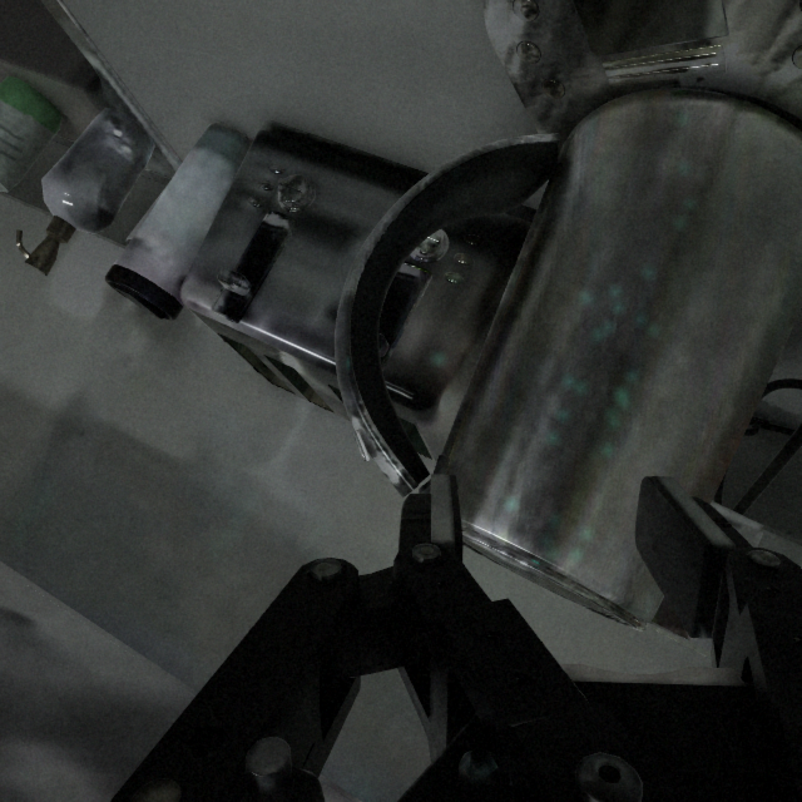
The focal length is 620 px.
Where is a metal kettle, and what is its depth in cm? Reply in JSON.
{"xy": [560, 442], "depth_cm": 25.3}
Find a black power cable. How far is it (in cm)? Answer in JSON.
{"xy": [765, 478], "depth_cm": 43.9}
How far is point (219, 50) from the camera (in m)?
0.482
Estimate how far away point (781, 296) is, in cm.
27.1
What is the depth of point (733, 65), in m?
0.266
